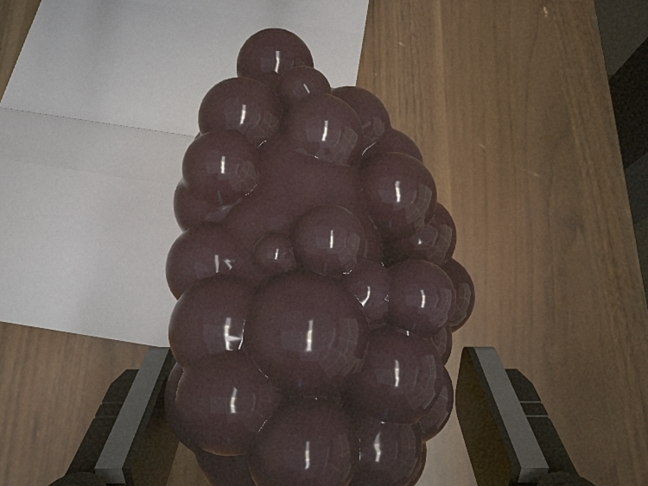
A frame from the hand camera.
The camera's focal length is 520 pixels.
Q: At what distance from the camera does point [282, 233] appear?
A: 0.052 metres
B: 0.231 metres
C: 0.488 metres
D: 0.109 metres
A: D: 0.109 metres
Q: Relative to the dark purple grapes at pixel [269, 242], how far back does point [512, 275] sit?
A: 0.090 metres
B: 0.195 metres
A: B: 0.195 metres
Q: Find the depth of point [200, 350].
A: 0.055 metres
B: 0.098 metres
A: B: 0.098 metres
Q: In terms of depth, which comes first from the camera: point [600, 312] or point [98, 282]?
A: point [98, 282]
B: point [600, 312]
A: A: point [98, 282]
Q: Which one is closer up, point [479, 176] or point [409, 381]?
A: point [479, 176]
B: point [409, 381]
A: B: point [409, 381]
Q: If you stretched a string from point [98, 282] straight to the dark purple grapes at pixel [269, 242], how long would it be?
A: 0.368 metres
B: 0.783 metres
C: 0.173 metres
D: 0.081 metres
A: C: 0.173 metres
